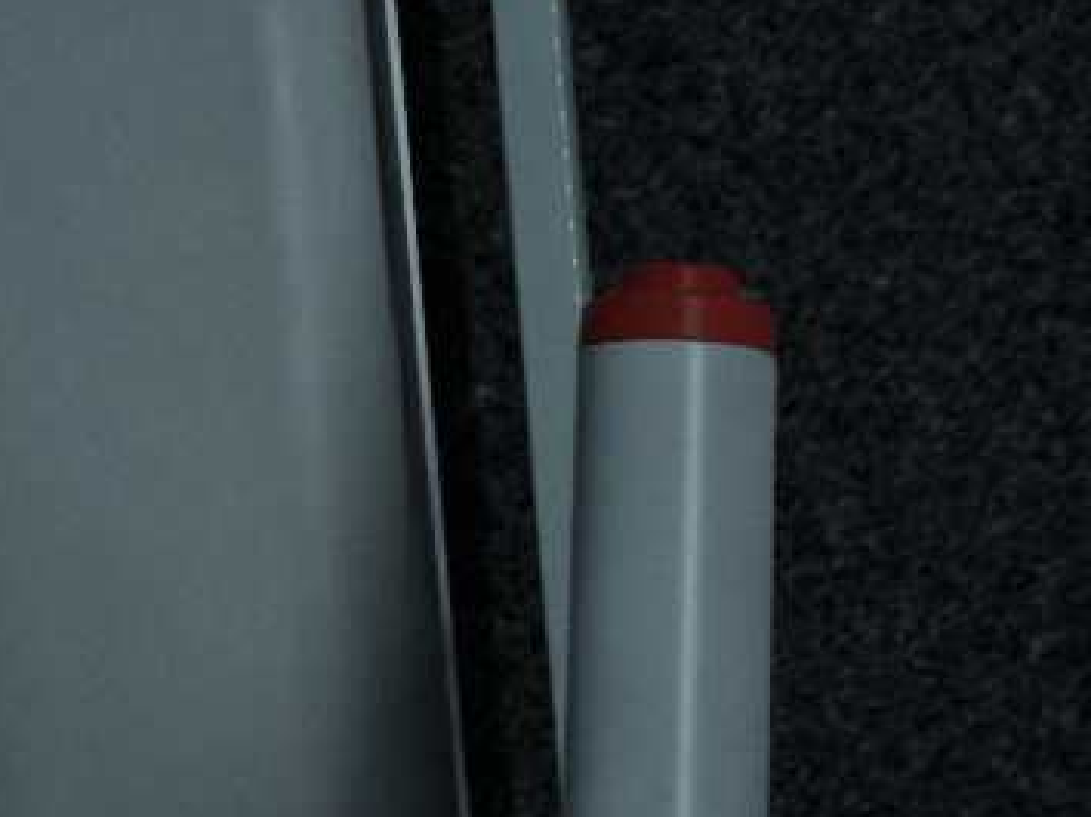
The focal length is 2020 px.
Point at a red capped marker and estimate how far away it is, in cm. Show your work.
Pixel: (698, 491)
Endpoints: (564, 703), (769, 706)
Apparent size = √((769 − 564)² + (706 − 703)²) = 205 px
Actual size ≈ 1.8 cm
Depth = focal length × actual size / apparent size = 2020 × 1.8 / 205 = 17.7 cm
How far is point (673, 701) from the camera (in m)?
0.167
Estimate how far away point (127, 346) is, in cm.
27.0
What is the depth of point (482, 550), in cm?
94.8
